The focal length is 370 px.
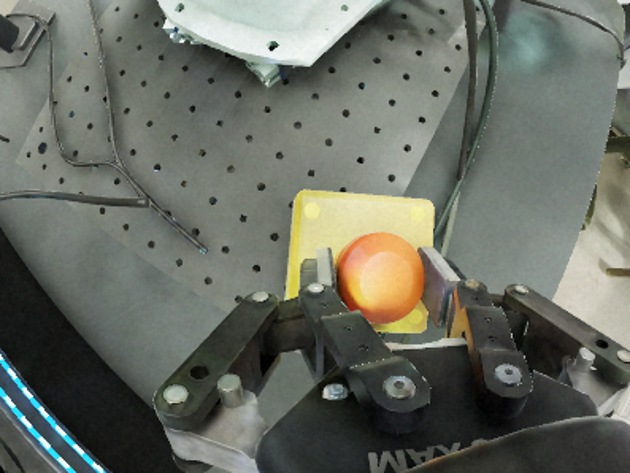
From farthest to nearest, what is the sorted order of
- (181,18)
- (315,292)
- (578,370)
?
1. (181,18)
2. (315,292)
3. (578,370)

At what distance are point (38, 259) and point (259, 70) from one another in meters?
0.247

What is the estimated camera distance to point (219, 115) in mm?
252

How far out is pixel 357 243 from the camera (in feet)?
0.494

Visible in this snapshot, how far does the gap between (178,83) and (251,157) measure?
0.282ft

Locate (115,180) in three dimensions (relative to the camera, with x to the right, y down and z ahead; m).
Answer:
(-0.153, -0.042, 0.251)

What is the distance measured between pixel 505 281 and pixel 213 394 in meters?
0.254

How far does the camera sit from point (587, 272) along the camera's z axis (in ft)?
3.673

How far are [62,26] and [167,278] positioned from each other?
10.76 inches

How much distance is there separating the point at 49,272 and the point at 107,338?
79 millimetres

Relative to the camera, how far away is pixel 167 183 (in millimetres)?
251

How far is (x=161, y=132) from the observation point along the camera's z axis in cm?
25.1

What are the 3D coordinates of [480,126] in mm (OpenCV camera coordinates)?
(121, -79, 242)

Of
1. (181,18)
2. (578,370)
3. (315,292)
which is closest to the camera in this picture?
(578,370)

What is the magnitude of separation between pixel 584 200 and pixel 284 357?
11.28 inches

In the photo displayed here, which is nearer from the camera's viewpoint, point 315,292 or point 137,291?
point 315,292

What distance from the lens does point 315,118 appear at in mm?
253

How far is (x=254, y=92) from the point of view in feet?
0.827

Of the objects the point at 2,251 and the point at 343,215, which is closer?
the point at 343,215

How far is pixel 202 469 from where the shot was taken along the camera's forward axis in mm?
78

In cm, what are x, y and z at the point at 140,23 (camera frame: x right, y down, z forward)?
(-14.8, -18.0, 25.1)

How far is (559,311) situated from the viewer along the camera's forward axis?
104 millimetres

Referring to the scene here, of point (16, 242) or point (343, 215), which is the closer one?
point (343, 215)
